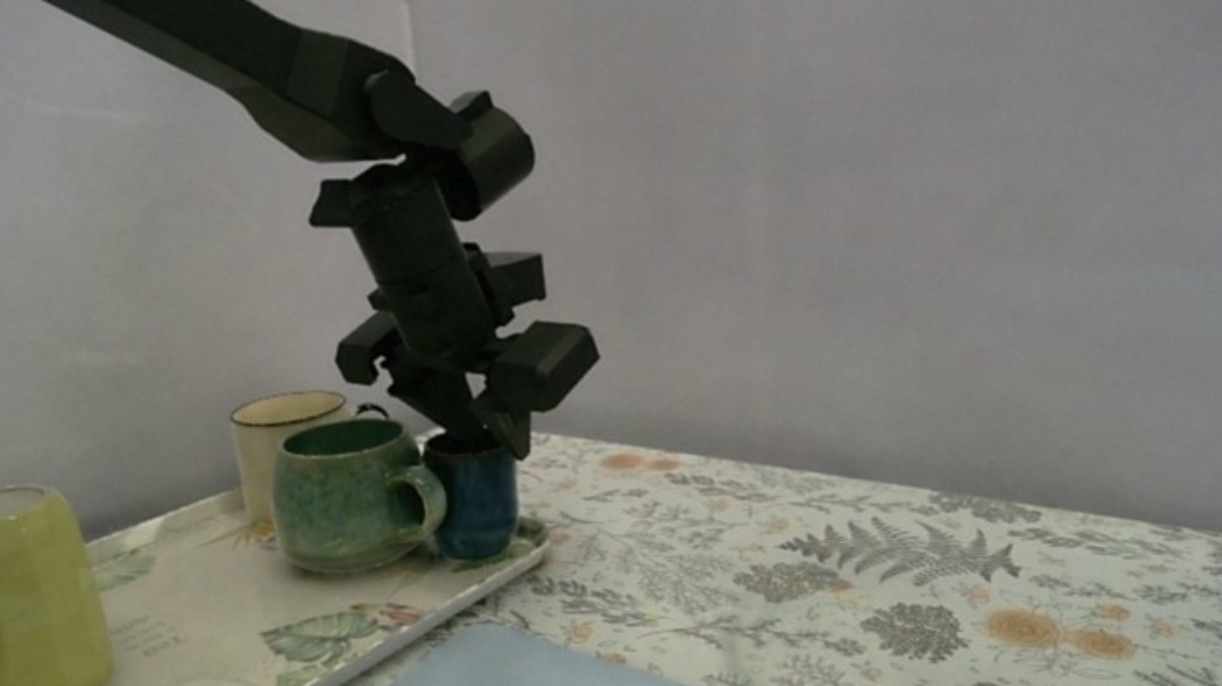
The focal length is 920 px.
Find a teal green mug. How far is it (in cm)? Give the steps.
Location: (368, 499)
Edge pixels: (271, 514), (433, 473)
Size in pixels = sqrt((433 - 271)**2 + (514 - 473)**2) = 167 px
Actual size ~ 11.9 cm
Depth = focal length * actual size / size in pixels = 920 * 11.9 / 167 = 65.6 cm
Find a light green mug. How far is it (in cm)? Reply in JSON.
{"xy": [17, 547], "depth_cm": 48.1}
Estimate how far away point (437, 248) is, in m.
0.538
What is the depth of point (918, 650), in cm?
51.6
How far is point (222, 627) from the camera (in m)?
0.581
